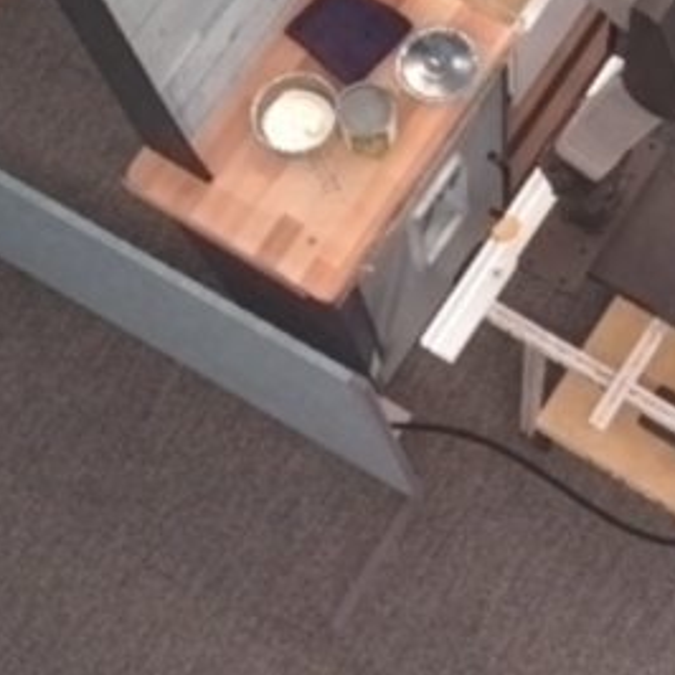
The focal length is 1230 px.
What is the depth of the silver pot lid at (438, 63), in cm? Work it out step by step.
Real size: about 9.5 cm
Endpoints: (395, 63), (479, 63)
Apparent size = 479 - 395 = 84 px
Distance = focal length * real size / apparent size = 1230 * 9.5 / 84 = 139.1 cm
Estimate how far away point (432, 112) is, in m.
1.382
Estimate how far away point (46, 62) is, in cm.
201.4
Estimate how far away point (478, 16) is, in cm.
140.2
